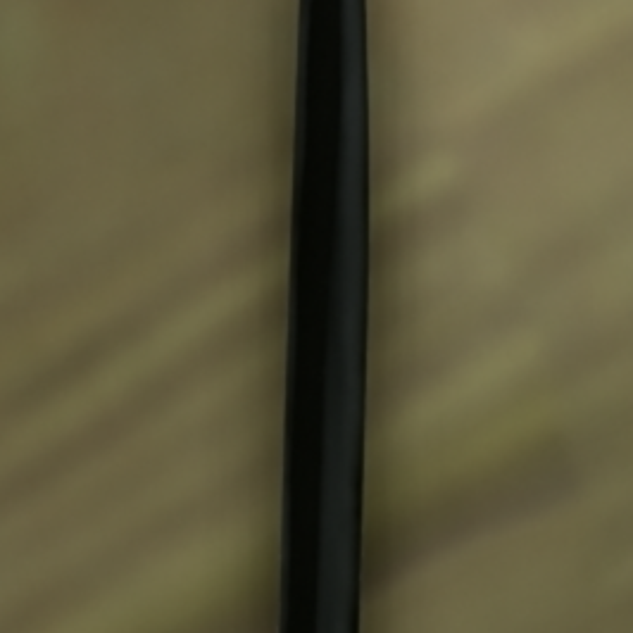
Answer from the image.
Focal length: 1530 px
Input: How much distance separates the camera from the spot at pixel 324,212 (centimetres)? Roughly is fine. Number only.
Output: 11
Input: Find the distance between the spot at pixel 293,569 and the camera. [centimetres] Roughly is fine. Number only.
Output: 12
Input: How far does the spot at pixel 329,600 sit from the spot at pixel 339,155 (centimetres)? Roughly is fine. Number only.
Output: 4
